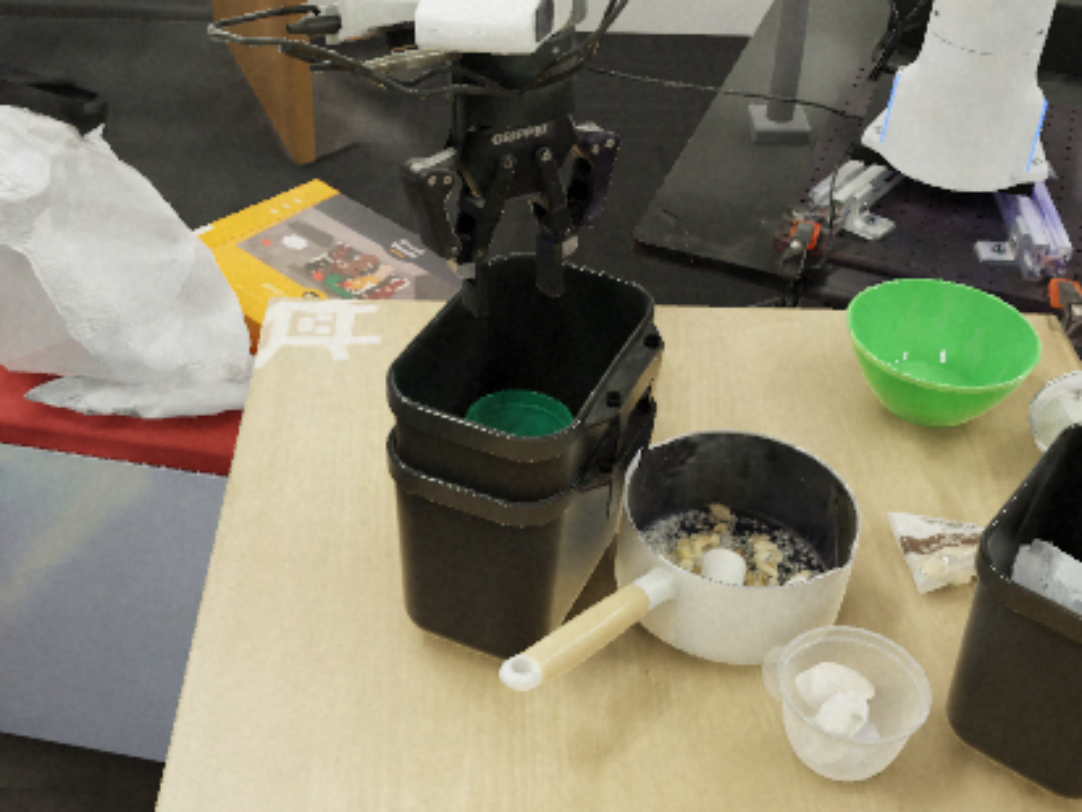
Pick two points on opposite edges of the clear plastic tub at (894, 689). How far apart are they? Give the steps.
Actual size ≈ 9.3 cm
Edges: (817, 628), (886, 767)
Size in the image = √((886 - 817)² + (767 - 628)²) = 155 px
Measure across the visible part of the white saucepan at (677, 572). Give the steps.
Actual size ≈ 15.5 cm
Edges: (663, 441), (686, 651)
Size in the image = √((686 - 663)² + (651 - 441)²) = 211 px
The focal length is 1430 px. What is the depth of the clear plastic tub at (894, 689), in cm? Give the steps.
Depth = focal length × actual size / size in the image = 1430 × 9.3 / 155 = 85.8 cm
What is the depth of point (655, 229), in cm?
148.2
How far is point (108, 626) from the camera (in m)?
1.643
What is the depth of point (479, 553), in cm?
90.0
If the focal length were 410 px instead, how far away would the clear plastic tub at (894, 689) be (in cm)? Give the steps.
Depth = focal length × actual size / size in the image = 410 × 9.3 / 155 = 24.6 cm
